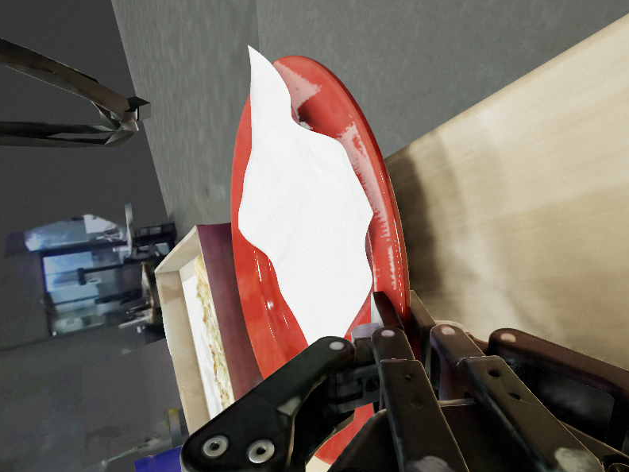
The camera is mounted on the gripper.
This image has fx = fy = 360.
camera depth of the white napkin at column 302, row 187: 25.9 cm
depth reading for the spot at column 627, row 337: 10.7 cm
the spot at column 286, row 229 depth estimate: 29.3 cm
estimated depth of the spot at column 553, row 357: 10.3 cm
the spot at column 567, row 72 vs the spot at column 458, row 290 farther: the spot at column 458, row 290
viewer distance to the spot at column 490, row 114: 13.6 cm
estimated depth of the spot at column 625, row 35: 9.7 cm
